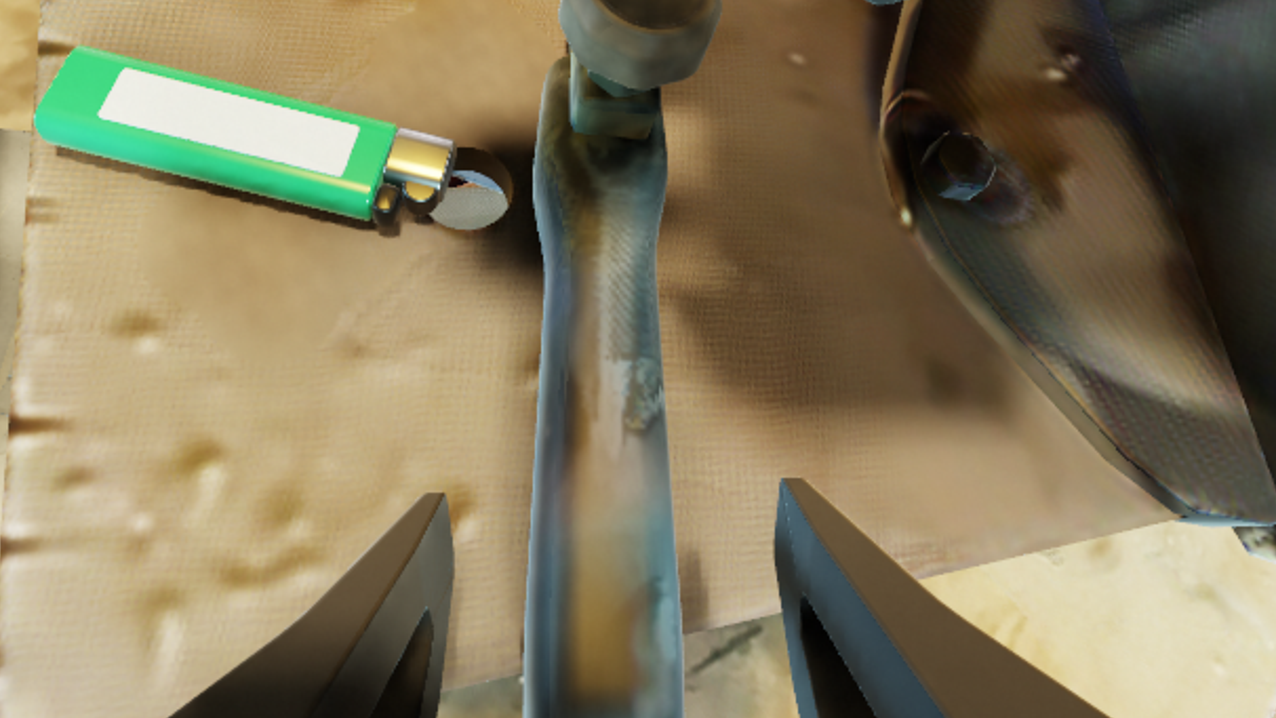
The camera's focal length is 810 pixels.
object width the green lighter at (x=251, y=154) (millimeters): 22
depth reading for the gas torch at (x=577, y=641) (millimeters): 124
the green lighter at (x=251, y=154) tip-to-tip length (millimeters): 82
